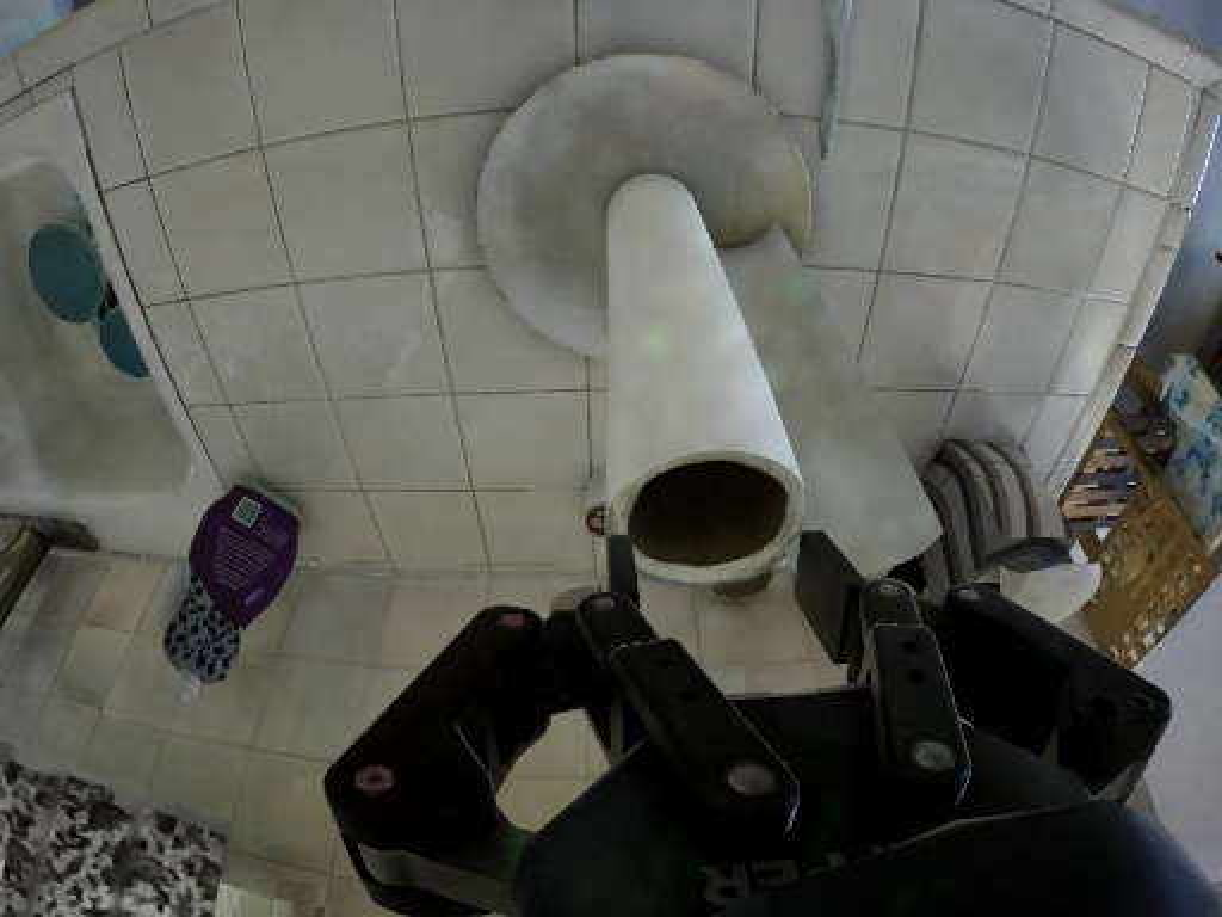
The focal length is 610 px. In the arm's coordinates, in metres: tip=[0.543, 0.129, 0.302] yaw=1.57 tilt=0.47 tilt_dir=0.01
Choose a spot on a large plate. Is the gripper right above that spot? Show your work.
Large plate: pixel (581, 151)
Going straight down, the gripper lands at: (651, 226)
Gap right in the picture ~ -0.044 m
Gap up in the picture ~ 0.043 m
Picture right, in the arm's axes = (cos(yaw), sin(yaw)) = (cos(1.57), sin(1.57)) = (0.001, 1.000)
Picture up, in the arm's axes = (-sin(yaw), cos(yaw)) = (-1.000, 0.001)
Move = gap right * picture right + gap up * picture up = -0.044 * (0.001, 1.000) + 0.043 * (-1.000, 0.001) = (-0.043, -0.044) m
Target = tip + move = (0.543, 0.129) + (-0.043, -0.044) = (0.500, 0.085) m
Length of the move = sqrt((-0.043)**2 + (-0.044)**2) = 0.062 m
Lined up (within 0.02 m)? 0.062 >= 0.02, so no
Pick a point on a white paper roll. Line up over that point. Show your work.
White paper roll: pixel (793, 438)
Going straight down, the gripper lands at: (651, 226)
Gap right in the picture ~ 0.050 m
Gap up in the picture ~ -0.030 m
Picture right, in the arm's axes = (cos(yaw), sin(yaw)) = (cos(1.57), sin(1.57)) = (0.001, 1.000)
Picture up, in the arm's axes = (-sin(yaw), cos(yaw)) = (-1.000, 0.001)
Move = gap right * picture right + gap up * picture up = 0.050 * (0.001, 1.000) + (-0.030) * (-1.000, 0.001) = (0.030, 0.050) m
Target = tip + move = (0.543, 0.129) + (0.030, 0.050) = (0.573, 0.179) m
Length of the move = sqrt(0.030**2 + 0.050**2) = 0.058 m
Lined up already (within 0.02 m)? 0.058 >= 0.02, so no
